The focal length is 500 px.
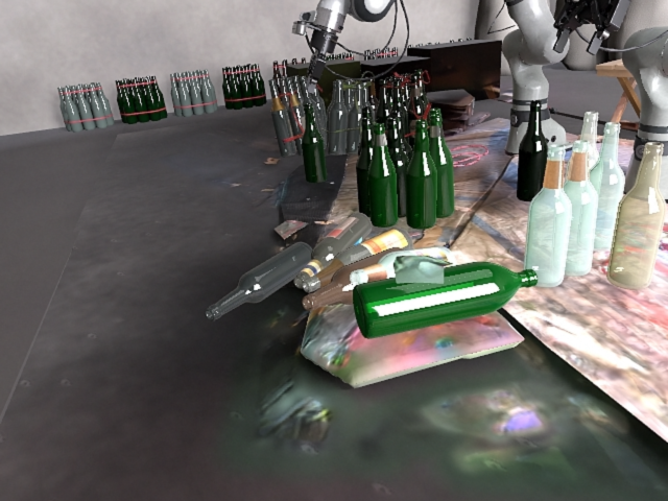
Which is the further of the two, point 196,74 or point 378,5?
point 196,74

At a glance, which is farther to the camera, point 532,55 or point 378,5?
point 532,55

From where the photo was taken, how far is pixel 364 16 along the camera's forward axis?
4.533 feet

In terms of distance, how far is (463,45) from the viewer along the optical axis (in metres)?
2.618

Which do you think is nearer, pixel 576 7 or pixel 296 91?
pixel 576 7

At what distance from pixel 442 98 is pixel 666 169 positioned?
1.049 metres

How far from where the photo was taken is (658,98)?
1182 mm

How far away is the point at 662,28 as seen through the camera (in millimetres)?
1162

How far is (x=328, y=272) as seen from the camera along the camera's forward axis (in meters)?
0.977

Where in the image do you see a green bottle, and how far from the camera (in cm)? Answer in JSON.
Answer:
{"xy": [390, 311], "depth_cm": 76.4}

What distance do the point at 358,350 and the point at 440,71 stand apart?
220.7 cm

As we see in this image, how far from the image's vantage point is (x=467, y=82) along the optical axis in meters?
2.703

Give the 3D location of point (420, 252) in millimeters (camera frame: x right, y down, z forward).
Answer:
(156, 3, 916)

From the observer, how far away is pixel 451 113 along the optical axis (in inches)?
81.54

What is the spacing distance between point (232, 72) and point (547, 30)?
7.229ft

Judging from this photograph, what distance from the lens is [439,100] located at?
2.076m

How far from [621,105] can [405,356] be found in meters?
1.511

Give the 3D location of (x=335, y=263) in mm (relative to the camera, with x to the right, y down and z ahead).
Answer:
(3, 26, 992)
